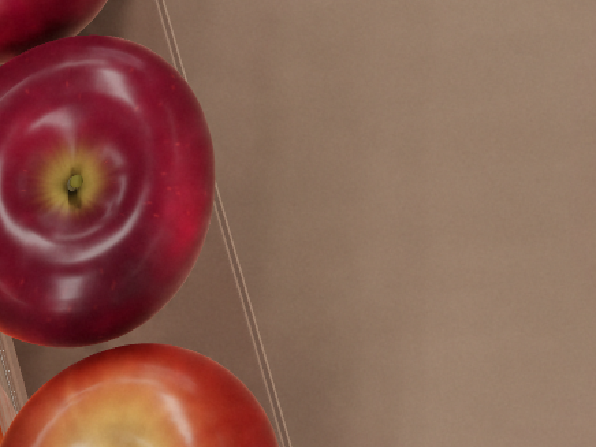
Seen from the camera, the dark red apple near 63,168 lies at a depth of 0.715 meters.
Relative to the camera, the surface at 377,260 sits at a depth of 0.972 meters.
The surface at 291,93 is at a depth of 0.983 meters.
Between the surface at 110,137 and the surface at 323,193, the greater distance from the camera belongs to the surface at 323,193.
